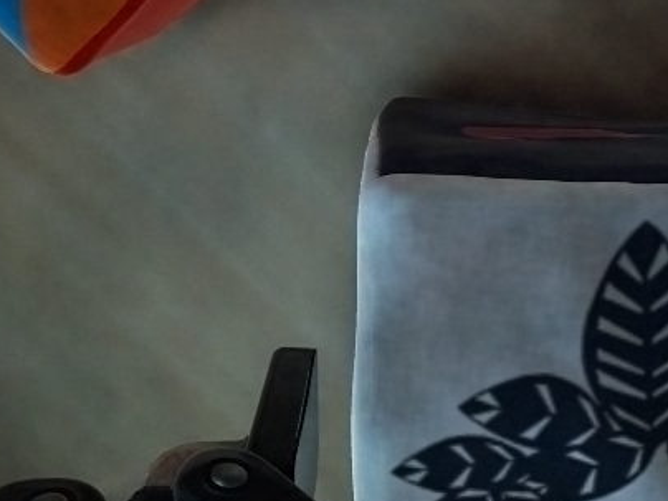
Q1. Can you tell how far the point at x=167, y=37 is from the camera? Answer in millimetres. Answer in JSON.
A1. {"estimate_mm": 221}

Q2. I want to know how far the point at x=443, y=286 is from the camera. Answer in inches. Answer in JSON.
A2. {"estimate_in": 6}

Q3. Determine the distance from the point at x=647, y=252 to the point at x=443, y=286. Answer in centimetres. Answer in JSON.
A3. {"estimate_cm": 3}

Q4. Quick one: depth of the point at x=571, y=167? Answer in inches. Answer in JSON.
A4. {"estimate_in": 6}

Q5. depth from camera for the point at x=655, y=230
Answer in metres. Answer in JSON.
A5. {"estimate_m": 0.15}

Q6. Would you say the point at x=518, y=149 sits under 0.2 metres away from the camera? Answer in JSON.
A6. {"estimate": true}

